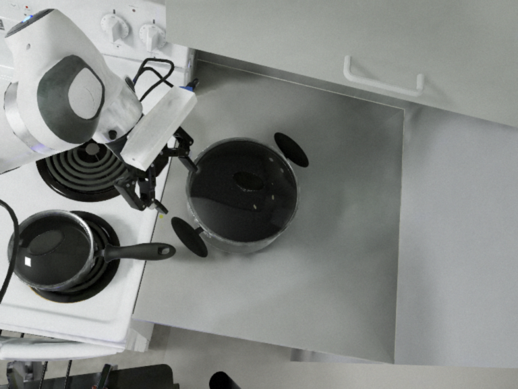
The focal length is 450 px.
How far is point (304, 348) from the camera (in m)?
0.928
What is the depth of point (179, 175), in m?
1.006
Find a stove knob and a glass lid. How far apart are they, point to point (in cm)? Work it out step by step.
Stove knob: pixel (158, 36), depth ≈ 86.3 cm
Glass lid: pixel (221, 196), depth ≈ 87.0 cm
Offset in the image plane ≈ 32.9 cm
Depth offset = 87.0 − 86.3 = 0.7 cm
Distance = √(offset in the image plane² + depth offset²) = √(32.9² + 0.7²) = 32.9 cm
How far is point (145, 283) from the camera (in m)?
0.915
